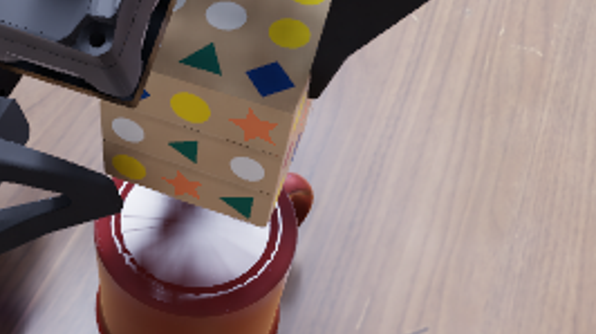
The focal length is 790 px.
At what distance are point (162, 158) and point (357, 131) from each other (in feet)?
0.766

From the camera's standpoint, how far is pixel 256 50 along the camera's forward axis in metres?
0.220

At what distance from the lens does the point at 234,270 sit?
30.4 cm

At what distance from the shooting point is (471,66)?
1.652ft

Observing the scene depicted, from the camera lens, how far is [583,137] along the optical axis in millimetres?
482

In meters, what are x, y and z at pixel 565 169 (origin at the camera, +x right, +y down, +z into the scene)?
(0.143, 0.002, 0.466)

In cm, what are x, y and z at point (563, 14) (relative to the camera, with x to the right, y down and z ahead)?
(16.5, -9.6, 54.3)

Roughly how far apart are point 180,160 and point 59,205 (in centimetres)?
4.2

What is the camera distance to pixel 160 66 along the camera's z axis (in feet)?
0.694

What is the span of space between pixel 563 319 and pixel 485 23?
20.3cm

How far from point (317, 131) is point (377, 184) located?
46 millimetres

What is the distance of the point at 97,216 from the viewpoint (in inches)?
9.49

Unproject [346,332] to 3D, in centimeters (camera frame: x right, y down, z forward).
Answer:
(2.2, 7.9, 38.4)

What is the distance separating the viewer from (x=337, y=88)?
47.7 cm

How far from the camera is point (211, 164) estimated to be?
0.768ft

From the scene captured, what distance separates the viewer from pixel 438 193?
0.442 meters
